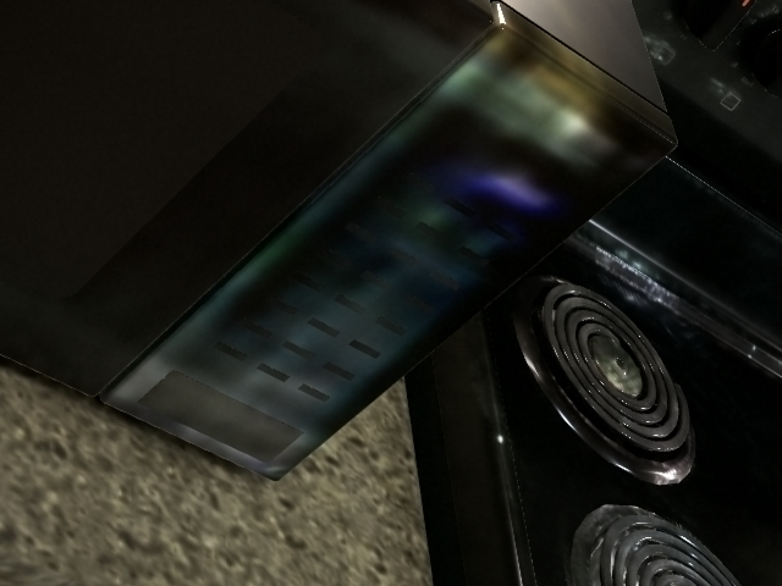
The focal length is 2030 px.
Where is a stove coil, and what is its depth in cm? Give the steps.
Location: (613, 382)
Opposite edges: (543, 302), (682, 441)
Apparent size = sqrt((682 - 543)^2 + (441 - 302)^2) = 197 px
Real size ≈ 14.7 cm
Depth = focal length * real size / apparent size = 2030 * 14.7 / 197 = 151.5 cm
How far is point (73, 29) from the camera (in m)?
0.95
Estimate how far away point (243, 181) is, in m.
1.03
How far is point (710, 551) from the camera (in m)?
1.45
